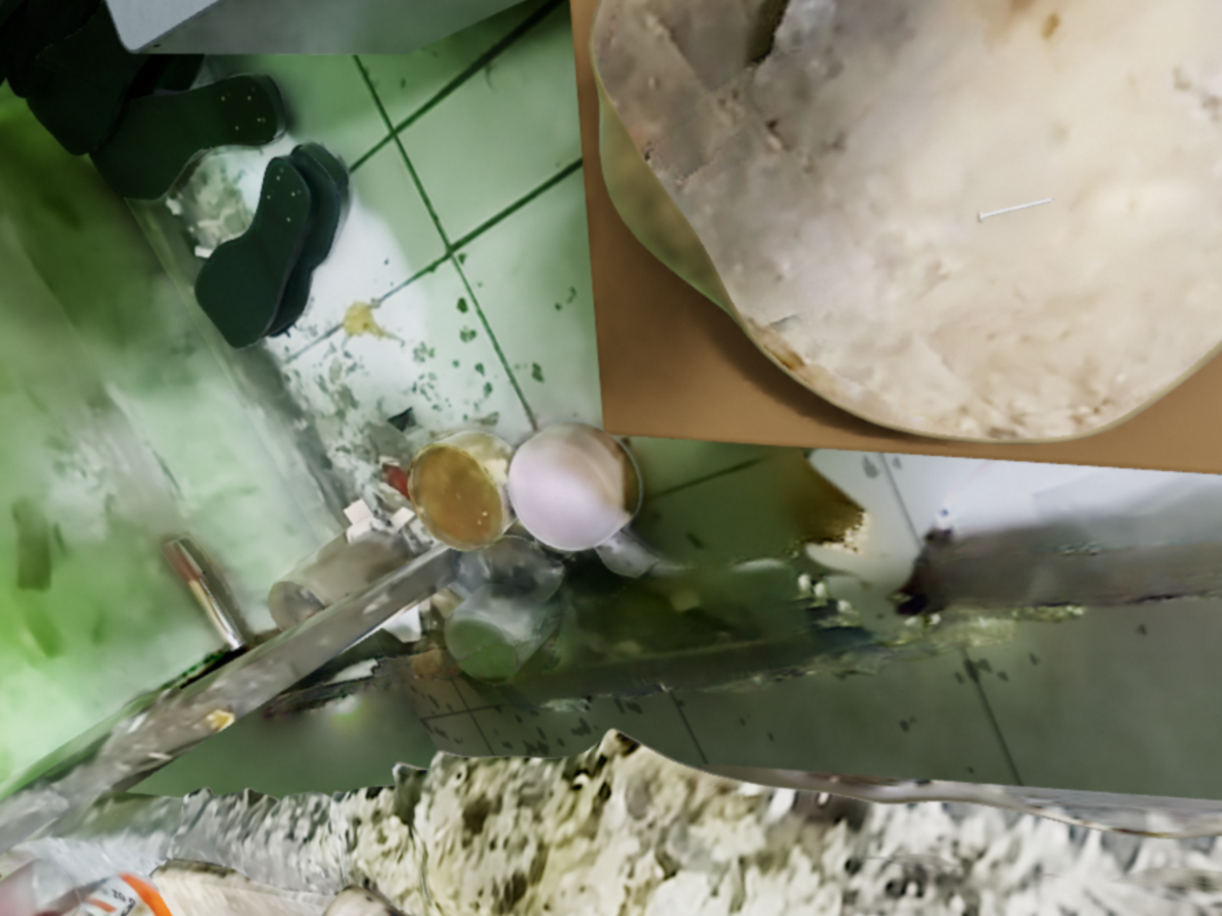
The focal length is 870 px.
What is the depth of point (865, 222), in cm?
25.4
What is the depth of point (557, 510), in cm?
83.5
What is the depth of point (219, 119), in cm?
86.7
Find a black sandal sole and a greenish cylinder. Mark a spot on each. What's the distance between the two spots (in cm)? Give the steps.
Black sandal sole: pixel (241, 289), depth: about 96.8 cm
Greenish cylinder: pixel (484, 620), depth: about 89.3 cm
Difference across the image: about 45.1 cm
Depth difference = 96.8 - 89.3 = 7.5 cm
Distance = sqrt(difference across the image^2 + depth difference^2) = sqrt(45.1^2 + 7.5^2) = 45.7 cm
